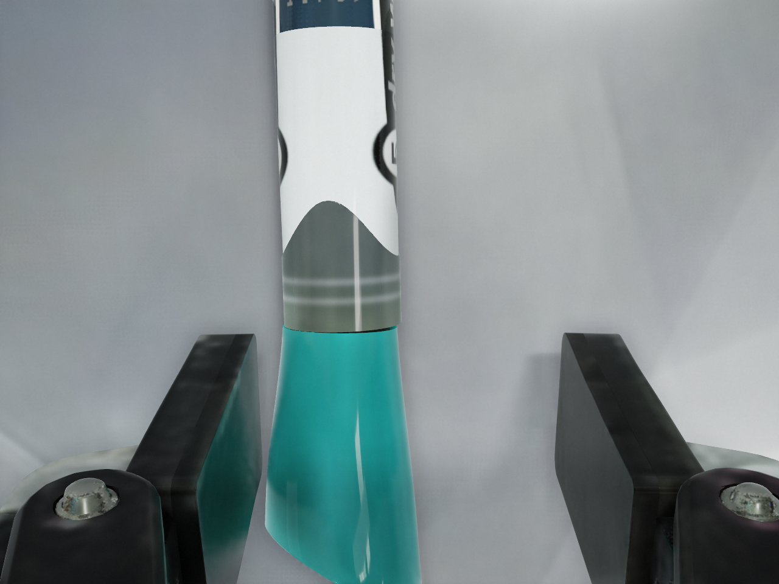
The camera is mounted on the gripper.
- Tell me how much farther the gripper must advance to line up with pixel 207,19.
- Around 23 mm.
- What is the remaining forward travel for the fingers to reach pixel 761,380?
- Around 9 mm.
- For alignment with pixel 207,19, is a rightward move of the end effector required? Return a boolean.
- False
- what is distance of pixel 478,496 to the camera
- Around 135 mm.
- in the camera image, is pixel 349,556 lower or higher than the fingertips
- Lower.
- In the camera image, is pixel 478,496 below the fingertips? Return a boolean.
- True.
